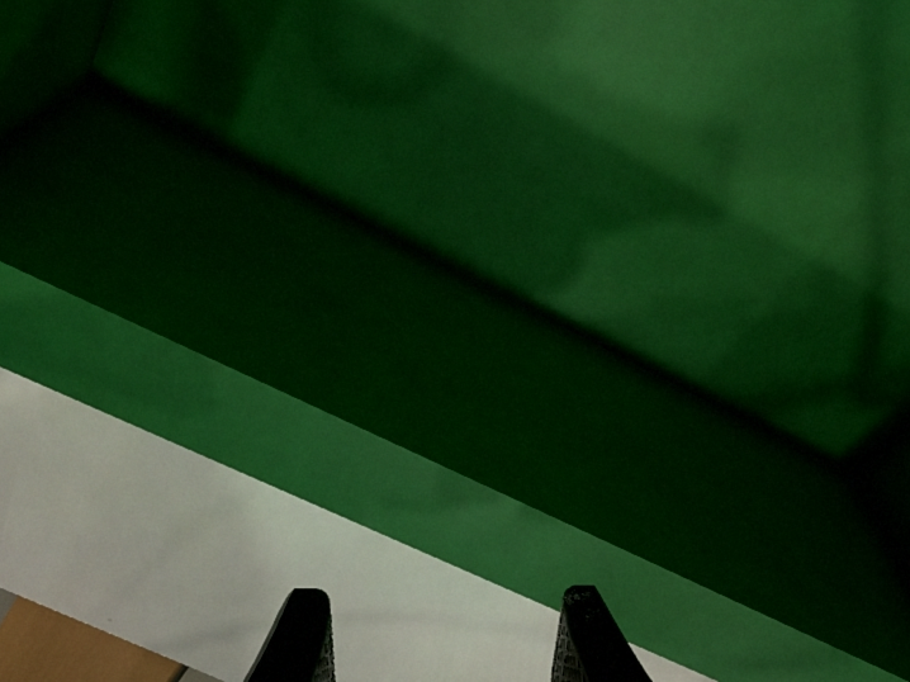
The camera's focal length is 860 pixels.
The gripper's vertical error to the spot at pixel (x=359, y=443), expressed in its own frame, is 0.005 m up.
Measured sideways from the fingers, the position of the spot at pixel (x=330, y=439) is 0.022 m to the left.
Along where the gripper points, the separation between its tips and the spot at pixel (x=359, y=443) is 0.039 m.
Relative to the gripper, the spot at pixel (x=359, y=443) is on the left.
With respect to the gripper tips, the lateral displacement of the spot at pixel (x=564, y=194) is 0.029 m to the right.
Measured along the approach axis, the fingertips are short of the spot at pixel (x=330, y=439) by 0.039 m.
